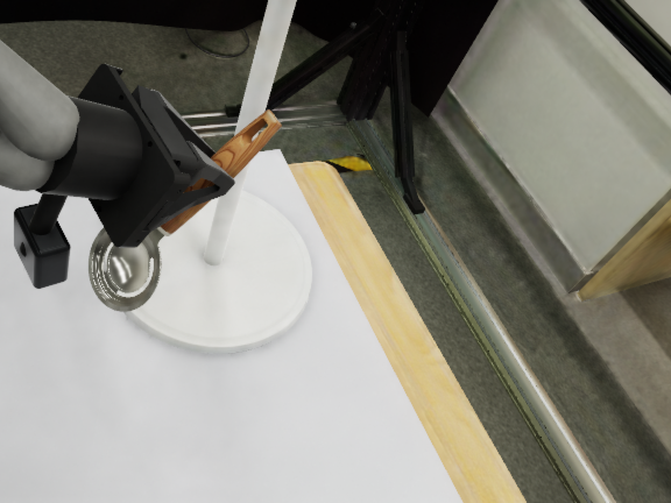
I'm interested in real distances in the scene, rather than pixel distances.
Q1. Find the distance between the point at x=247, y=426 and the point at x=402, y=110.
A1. The 3D distance between the point at x=247, y=426 and the point at x=402, y=110 comes to 122.6 centimeters.

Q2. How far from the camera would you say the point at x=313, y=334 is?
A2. The point at x=313, y=334 appears at a camera distance of 68.5 centimeters.

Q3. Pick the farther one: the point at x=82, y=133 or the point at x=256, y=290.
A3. Of the point at x=82, y=133 and the point at x=256, y=290, the camera is farther from the point at x=256, y=290.

